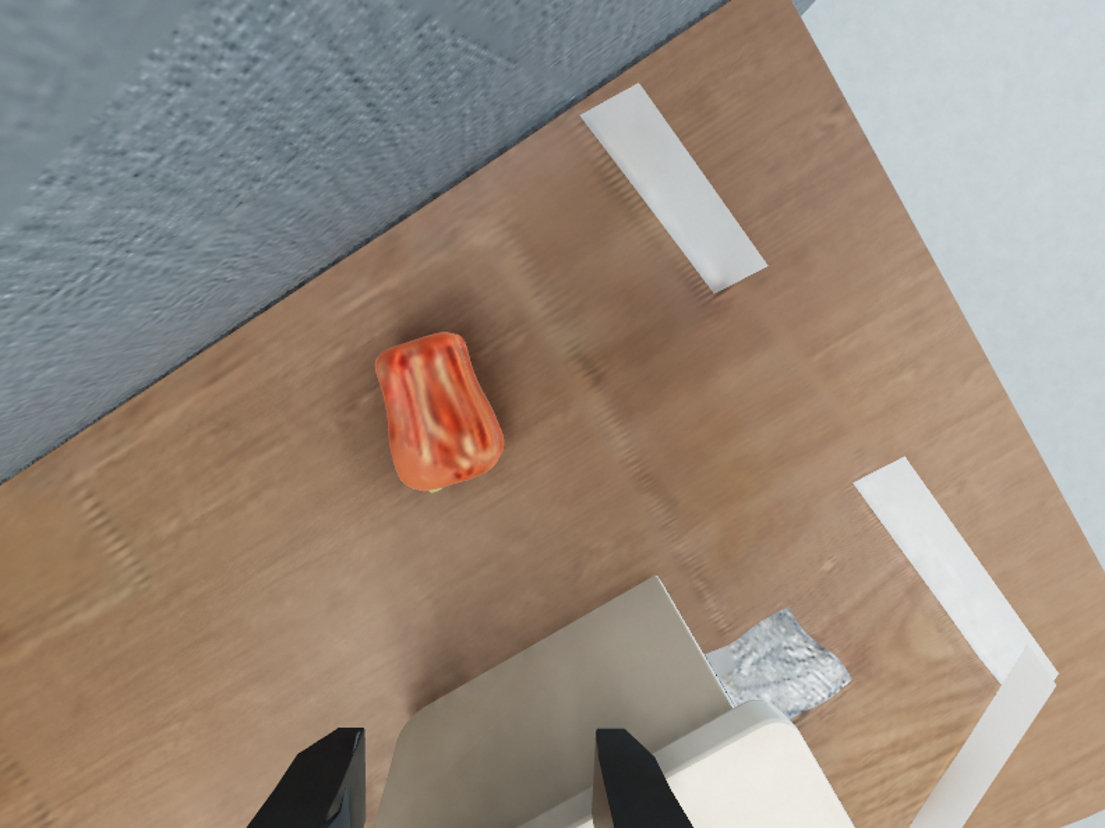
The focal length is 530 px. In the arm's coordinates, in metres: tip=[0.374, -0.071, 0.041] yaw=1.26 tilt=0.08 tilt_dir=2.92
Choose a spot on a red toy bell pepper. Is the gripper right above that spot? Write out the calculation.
Red toy bell pepper: at (456, 418)
Going straight down, the gripper lands at: (494, 552)
Offset right in the image: about -0.012 m
Offset up in the image: about 0.067 m
Image right, in the arm's axes = (cos(yaw), sin(yaw)) = (cos(1.26), sin(1.26)) = (0.306, 0.952)
Image up, in the arm's axes = (-sin(yaw), cos(yaw)) = (-0.952, 0.306)
Move = offset right * image right + offset up * image up = -0.012 * (0.306, 0.952) + 0.067 * (-0.952, 0.306) = (-0.067, 0.009) m
New position = tip + move = (0.374, -0.071) + (-0.067, 0.009) = (0.307, -0.062) m
Length of the move = sqrt((-0.067)^2 + 0.009^2) = 0.068 m
Lined up (within 0.02 m)? 0.068 >= 0.02, so no
